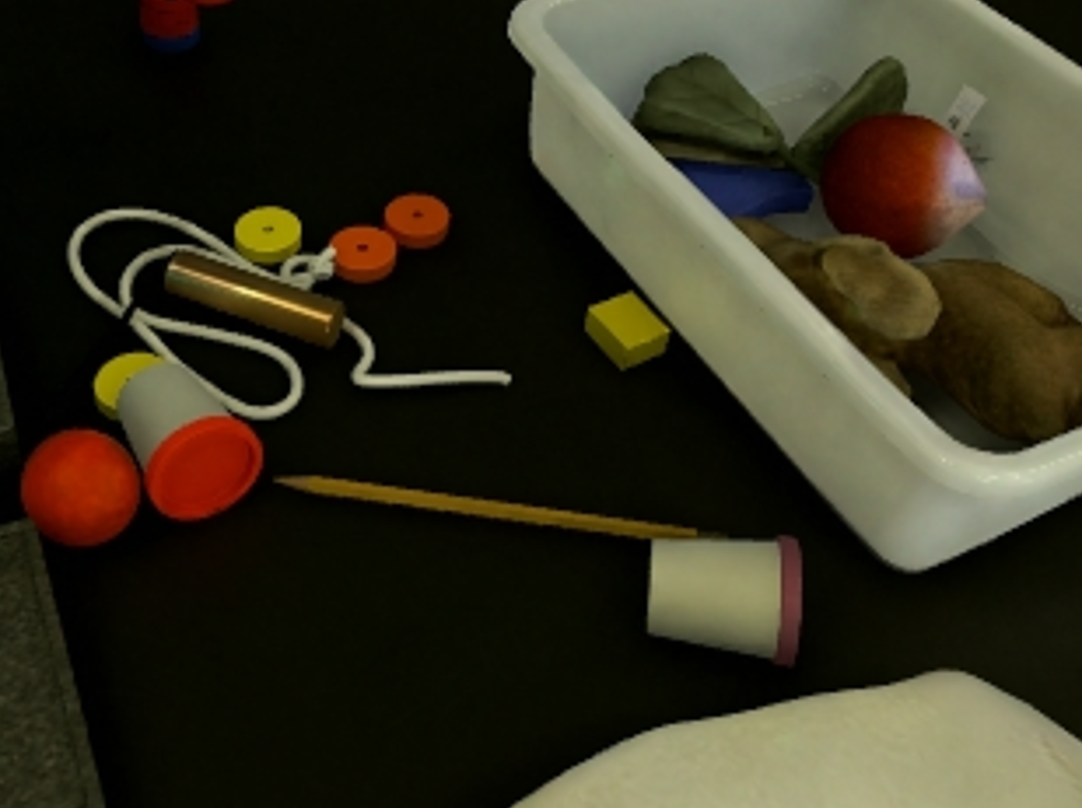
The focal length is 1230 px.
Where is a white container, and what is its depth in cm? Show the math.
Pixel: (695, 596)
Opposite edges: (647, 593), (780, 600)
Size in pixels = √((780 - 647)² + (600 - 593)²) = 133 px
Physical size ≈ 4.9 cm
Distance from the camera = focal length · physical size / size in pixels = 1230 · 4.9 / 133 = 45.3 cm
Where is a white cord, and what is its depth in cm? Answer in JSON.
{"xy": [313, 264], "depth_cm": 61.9}
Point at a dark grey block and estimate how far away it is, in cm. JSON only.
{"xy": [36, 792], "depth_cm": 39.8}
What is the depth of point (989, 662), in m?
0.50
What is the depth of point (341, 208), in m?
0.67
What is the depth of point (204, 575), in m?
0.49
